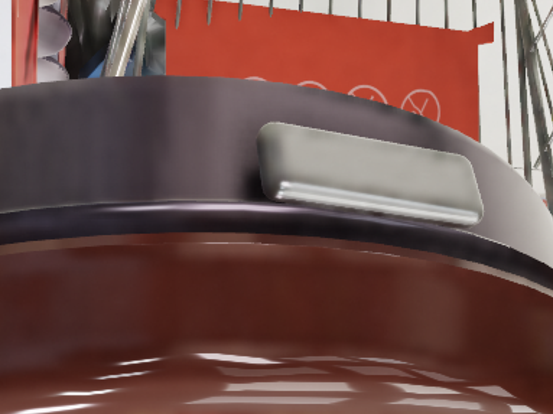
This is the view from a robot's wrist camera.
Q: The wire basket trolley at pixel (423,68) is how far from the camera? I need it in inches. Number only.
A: 31.2
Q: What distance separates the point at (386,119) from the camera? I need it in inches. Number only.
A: 2.0
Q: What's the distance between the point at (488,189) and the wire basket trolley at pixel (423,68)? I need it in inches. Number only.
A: 29.8
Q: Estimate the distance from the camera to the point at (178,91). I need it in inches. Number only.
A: 1.8
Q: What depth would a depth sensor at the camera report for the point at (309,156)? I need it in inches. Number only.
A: 1.7
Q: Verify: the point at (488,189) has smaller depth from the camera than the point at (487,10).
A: yes
